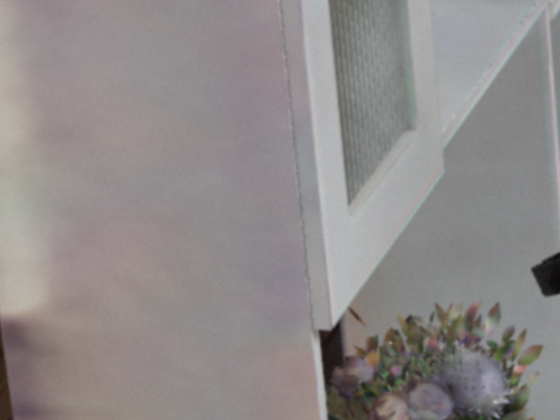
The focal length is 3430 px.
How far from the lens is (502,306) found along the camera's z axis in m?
3.243

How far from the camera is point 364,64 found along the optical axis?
2.569m

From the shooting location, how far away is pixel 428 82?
2.699 meters

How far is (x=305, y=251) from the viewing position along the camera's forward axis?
2.472 m

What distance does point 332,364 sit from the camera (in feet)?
11.686

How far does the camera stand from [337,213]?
8.178 feet

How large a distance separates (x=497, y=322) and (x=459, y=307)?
42 millimetres

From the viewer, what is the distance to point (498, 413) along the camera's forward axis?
2.923 metres

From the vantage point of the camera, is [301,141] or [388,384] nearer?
[301,141]

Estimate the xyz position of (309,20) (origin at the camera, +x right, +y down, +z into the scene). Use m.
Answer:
(0.021, -0.134, 2.416)

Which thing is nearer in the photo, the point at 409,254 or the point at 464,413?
the point at 464,413

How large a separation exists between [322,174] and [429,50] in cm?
27.8

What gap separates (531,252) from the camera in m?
3.211

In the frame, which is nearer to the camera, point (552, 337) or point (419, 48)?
point (419, 48)

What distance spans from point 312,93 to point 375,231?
19.0cm

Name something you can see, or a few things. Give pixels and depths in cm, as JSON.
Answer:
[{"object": "white cabinet door", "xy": [360, 31], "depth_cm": 255.6}]

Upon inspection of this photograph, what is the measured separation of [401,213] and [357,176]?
3.63 inches

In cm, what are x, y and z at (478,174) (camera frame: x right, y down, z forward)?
(18.5, -3.4, 319.6)
